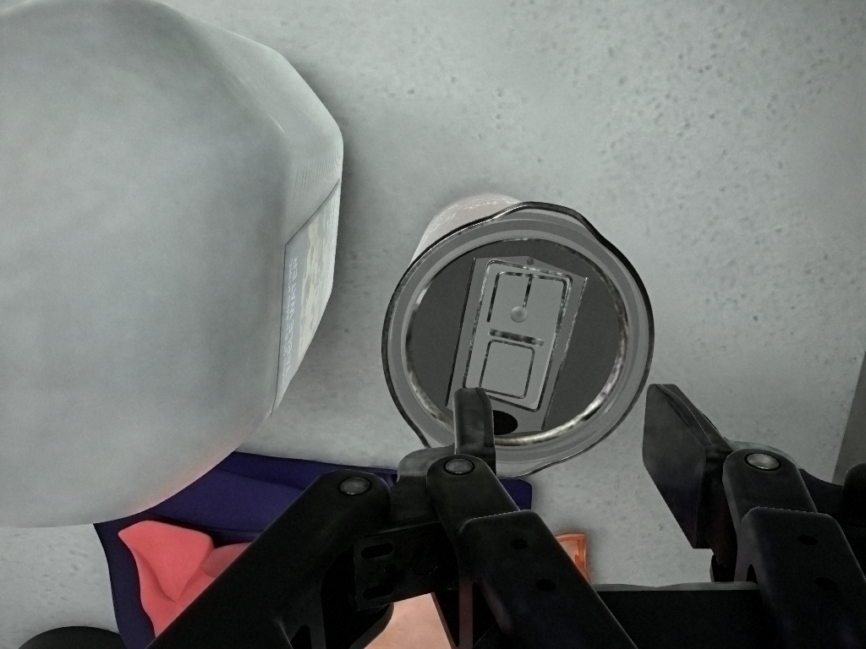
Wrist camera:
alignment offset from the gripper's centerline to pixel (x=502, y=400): left 0.8 centimetres, down 2.1 centimetres
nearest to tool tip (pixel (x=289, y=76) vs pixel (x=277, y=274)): pixel (x=277, y=274)
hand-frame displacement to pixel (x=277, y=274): left 7.6 centimetres, up 2.8 centimetres, forward 3.7 centimetres
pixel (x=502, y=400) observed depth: 23.3 centimetres
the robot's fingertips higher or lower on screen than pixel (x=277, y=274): lower
